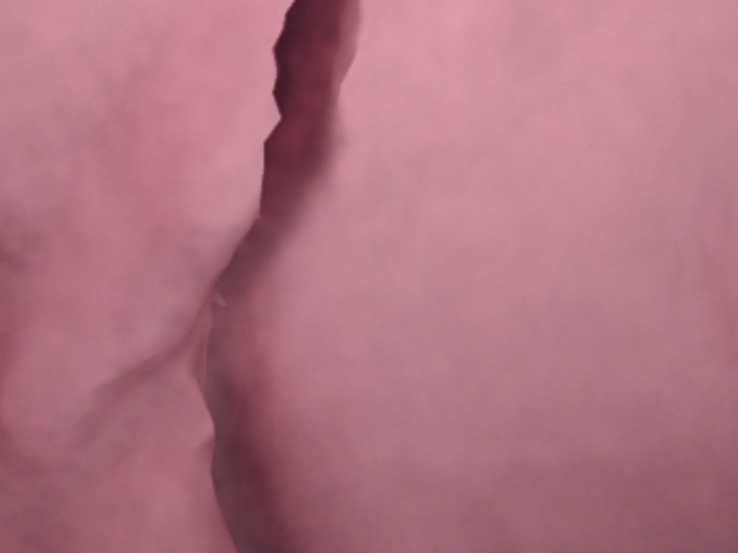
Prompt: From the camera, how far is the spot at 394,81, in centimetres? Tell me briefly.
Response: The depth of the spot at 394,81 is 8.3 centimetres.

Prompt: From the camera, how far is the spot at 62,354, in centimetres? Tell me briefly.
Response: The depth of the spot at 62,354 is 8.4 centimetres.

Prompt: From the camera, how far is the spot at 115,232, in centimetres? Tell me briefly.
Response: The depth of the spot at 115,232 is 8.1 centimetres.

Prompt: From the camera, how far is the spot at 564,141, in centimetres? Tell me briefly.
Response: The depth of the spot at 564,141 is 9.0 centimetres.

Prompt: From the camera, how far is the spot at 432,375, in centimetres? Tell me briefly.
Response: The depth of the spot at 432,375 is 8.9 centimetres.

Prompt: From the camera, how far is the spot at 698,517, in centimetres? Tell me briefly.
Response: The depth of the spot at 698,517 is 9.6 centimetres.

